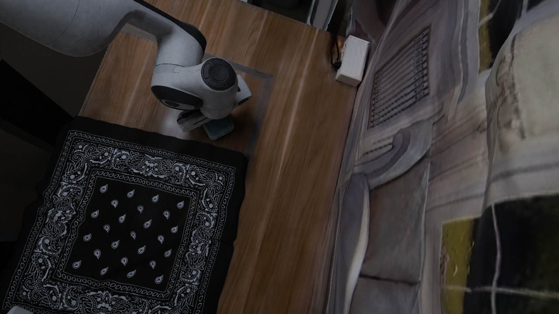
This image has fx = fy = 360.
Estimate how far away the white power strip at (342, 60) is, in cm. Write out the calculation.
Physical span ≈ 14.2 cm
Endpoints: (338, 80), (348, 37)
Span in the image = √((348 - 338)² + (80 - 37)²) = 44 px
Depth = focal length · physical span / span in the image = 360 · 14.2 / 44 = 116.2 cm
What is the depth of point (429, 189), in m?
0.53
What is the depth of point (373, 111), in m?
0.77
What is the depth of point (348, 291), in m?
0.62
